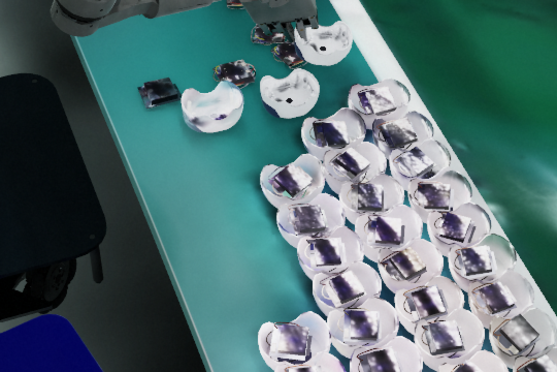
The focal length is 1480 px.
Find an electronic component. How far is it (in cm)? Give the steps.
Position in the image: (478, 265)
Edges: (450, 273), (513, 247)
Apparent size = √((513 − 450)² + (273 − 247)²) = 68 px
Real size ≈ 9.4 cm
Distance = focal length × real size / apparent size = 1480 × 9.4 / 68 = 204.6 cm
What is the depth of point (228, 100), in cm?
226.2
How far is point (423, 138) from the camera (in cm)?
221.3
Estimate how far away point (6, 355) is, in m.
2.272
